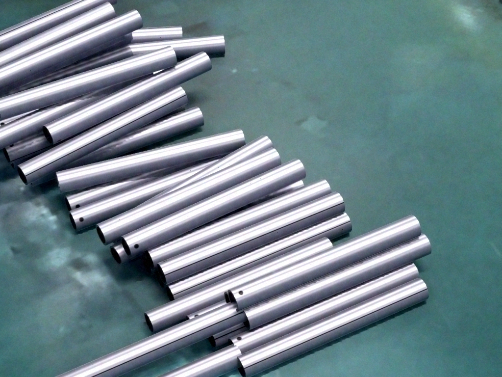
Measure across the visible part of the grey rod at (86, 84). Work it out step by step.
Actual size ≈ 1.6 cm
Edge pixels: (83, 72), (89, 92)
Size in pixels = sqrt((89 - 83)^2 + (92 - 72)^2) = 21 px
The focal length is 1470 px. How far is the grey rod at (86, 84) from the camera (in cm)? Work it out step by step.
Distance = focal length * actual size / size in pixels = 1470 * 1.6 / 21 = 112.0 cm
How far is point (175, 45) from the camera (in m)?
1.183
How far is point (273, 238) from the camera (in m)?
1.023
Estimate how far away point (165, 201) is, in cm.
101.4
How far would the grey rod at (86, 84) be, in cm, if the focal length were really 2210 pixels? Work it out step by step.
Distance = focal length * actual size / size in pixels = 2210 * 1.6 / 21 = 168.4 cm
